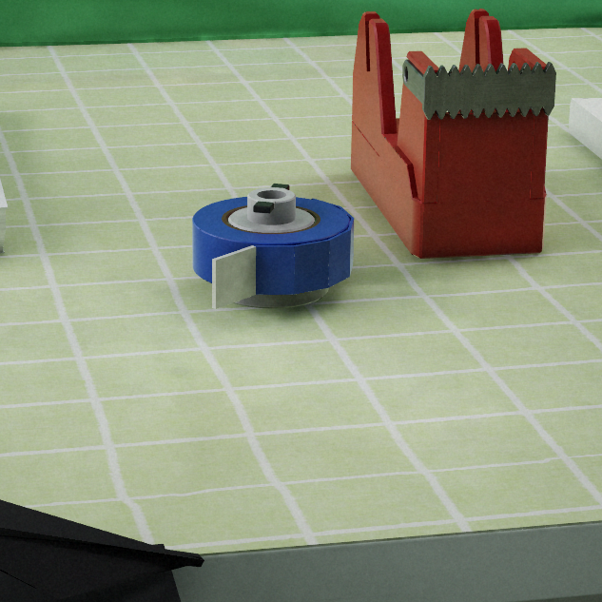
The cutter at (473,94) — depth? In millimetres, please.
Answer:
Approximately 823mm
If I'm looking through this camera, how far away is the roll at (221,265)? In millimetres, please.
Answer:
Approximately 756mm
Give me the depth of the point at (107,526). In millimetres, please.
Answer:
Approximately 613mm
